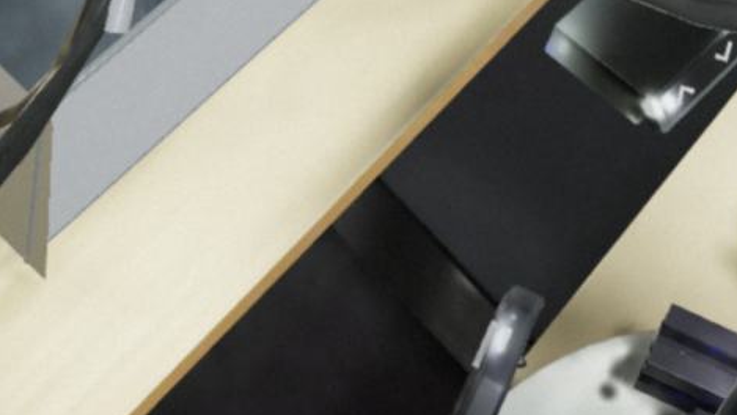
How much distance separates the camera from the spot at pixel (324, 334)? Round it. 72in.
Work out how far the spot at pixel (0, 121) is from the camera's viewpoint. Round it. 30in.
Distance, the spot at pixel (162, 200) to the spot at pixel (728, 349)? Round it. 8in.
